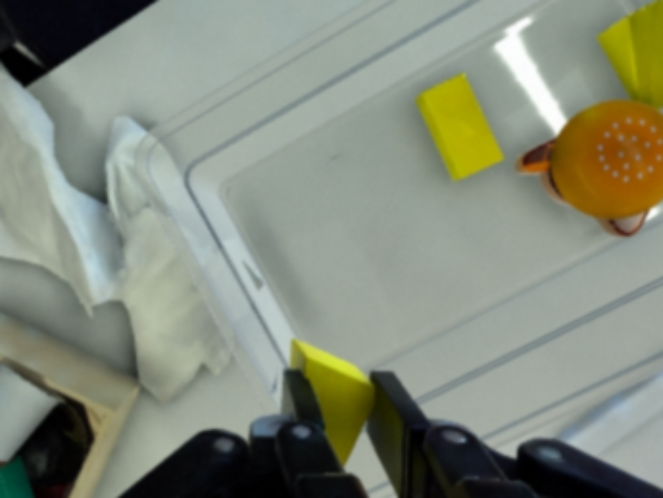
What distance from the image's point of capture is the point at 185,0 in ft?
1.094

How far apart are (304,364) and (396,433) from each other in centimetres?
3.3

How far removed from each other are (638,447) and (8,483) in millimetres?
393

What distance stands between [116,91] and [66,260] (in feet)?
0.412

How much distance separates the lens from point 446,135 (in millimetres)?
339

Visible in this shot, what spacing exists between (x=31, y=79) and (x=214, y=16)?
31.3cm

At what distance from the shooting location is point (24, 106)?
0.282 meters

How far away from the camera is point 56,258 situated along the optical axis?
295mm

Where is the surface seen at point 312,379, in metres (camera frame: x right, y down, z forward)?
(-0.008, 0.040, 0.155)

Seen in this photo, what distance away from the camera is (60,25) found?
1019mm

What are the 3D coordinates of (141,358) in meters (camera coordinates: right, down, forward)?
(-0.132, 0.075, 0.322)

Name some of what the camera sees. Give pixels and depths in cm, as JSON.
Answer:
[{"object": "yellow wedge block", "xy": [646, 29], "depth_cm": 34.4}]

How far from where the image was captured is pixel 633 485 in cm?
11.4

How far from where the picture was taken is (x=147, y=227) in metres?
0.295

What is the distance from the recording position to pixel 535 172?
0.350 meters
